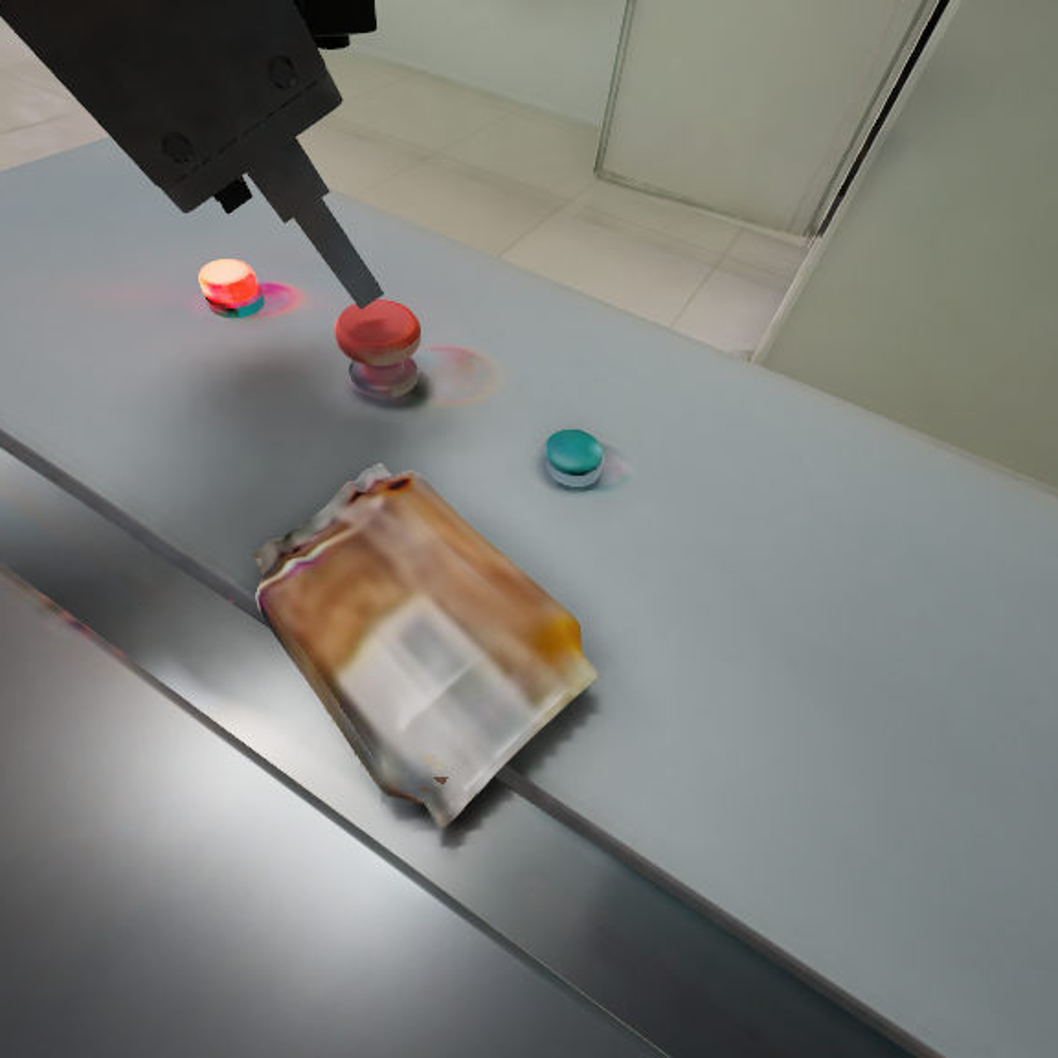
**Question:** How wide does the wrapped bread packet measure?
a) 0.117 meters
b) 0.045 meters
c) 0.028 meters
d) 0.072 meters
**Answer:** d

**Question:** What's the straight distance from the wrapped bread packet at pixel [406, 643] over to the green button at pixel [574, 458]?
a) 0.112 meters
b) 0.192 meters
c) 0.564 meters
d) 0.329 meters
**Answer:** a

